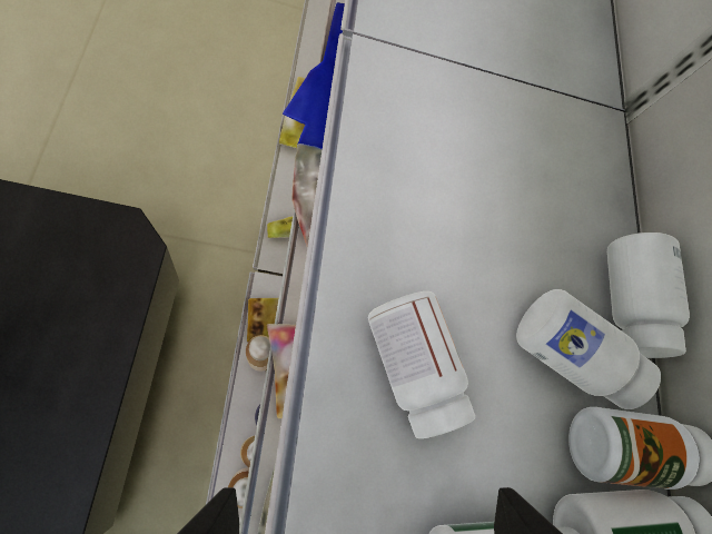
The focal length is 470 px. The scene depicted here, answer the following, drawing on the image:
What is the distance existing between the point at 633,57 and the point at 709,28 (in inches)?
3.33

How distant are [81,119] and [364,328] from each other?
1.129 m

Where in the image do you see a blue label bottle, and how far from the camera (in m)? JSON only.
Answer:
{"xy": [594, 348], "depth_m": 0.307}

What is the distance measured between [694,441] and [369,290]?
239 mm

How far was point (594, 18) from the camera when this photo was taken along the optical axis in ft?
1.615

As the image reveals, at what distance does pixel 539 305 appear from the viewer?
34.2 cm

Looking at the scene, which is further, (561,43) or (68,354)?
(68,354)

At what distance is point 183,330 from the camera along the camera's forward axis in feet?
3.403

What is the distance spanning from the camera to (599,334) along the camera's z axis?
309 mm

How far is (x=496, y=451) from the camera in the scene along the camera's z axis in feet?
1.044

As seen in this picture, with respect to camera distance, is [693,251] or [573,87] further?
[573,87]

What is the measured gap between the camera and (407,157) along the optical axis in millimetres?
378

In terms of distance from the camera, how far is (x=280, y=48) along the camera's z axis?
1.347 metres

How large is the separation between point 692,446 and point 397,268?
223mm

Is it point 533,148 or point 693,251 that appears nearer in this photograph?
point 693,251

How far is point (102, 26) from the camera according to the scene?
1.231 m

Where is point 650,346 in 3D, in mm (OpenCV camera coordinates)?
(208, 56, 331)

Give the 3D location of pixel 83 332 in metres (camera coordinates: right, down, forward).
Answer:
(-0.442, 0.106, 0.759)

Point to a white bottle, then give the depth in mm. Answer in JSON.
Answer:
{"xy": [411, 352], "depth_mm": 280}
